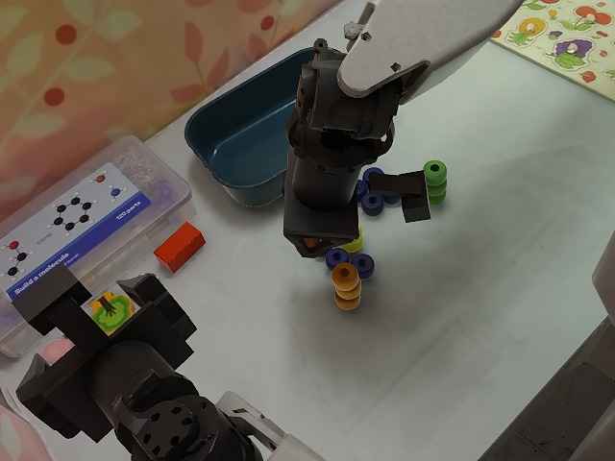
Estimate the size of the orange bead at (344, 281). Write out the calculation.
Physical span ≈ 3.0 cm
Edge pixels: (344, 263), (344, 291)
Apparent span = 291 - 263 = 28 px
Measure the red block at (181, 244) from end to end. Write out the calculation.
Physical span ≈ 6.0 cm
Edge pixels: (161, 264), (197, 230)
Apparent span = √((197 - 161)² + (264 - 230)²) = 50 px
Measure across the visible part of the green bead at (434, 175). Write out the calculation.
Physical span ≈ 2.9 cm
Edge pixels: (434, 160), (434, 185)
Apparent span = 185 - 160 = 25 px
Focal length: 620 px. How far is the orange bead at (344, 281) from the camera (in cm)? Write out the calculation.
Distance from the camera = focal length · physical span / apparent span = 620 · 3.0 / 28 = 66.4 cm
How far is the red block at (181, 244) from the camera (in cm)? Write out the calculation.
Distance from the camera = focal length · physical span / apparent span = 620 · 6.0 / 50 = 74.4 cm
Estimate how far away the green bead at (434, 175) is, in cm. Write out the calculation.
Distance from the camera = focal length · physical span / apparent span = 620 · 2.9 / 25 = 71.9 cm
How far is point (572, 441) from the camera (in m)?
1.057
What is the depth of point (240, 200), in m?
0.767
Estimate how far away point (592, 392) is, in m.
1.096
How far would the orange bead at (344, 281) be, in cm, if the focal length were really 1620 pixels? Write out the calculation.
Distance from the camera = focal length · physical span / apparent span = 1620 · 3.0 / 28 = 173.6 cm
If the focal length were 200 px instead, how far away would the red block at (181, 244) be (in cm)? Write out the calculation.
Distance from the camera = focal length · physical span / apparent span = 200 · 6.0 / 50 = 24.0 cm
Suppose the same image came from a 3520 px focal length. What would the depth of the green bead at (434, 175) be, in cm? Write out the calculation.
Distance from the camera = focal length · physical span / apparent span = 3520 · 2.9 / 25 = 408.3 cm
